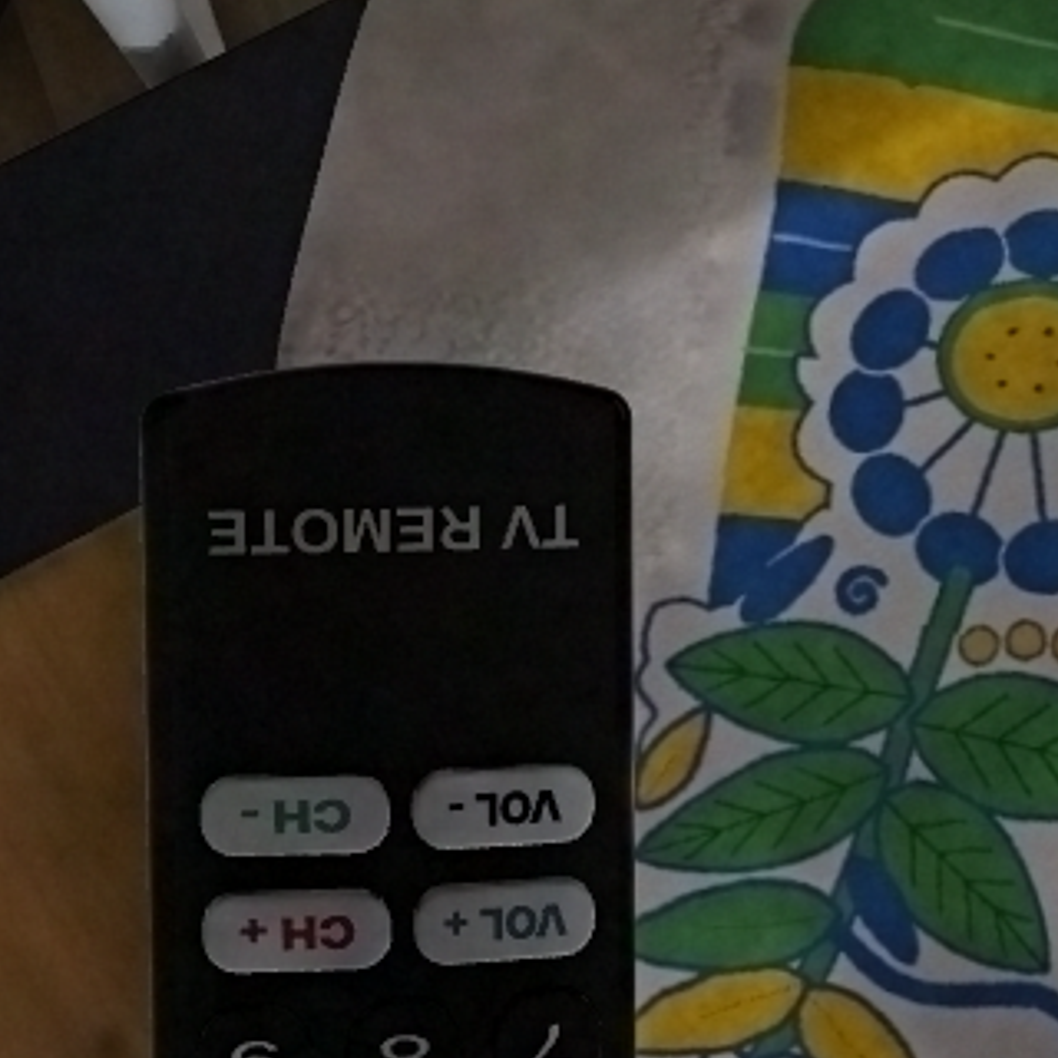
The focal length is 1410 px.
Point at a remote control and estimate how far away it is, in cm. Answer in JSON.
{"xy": [428, 970], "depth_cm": 10.5}
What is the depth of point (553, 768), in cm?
10.5
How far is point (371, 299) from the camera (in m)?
0.165
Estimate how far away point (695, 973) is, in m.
0.167
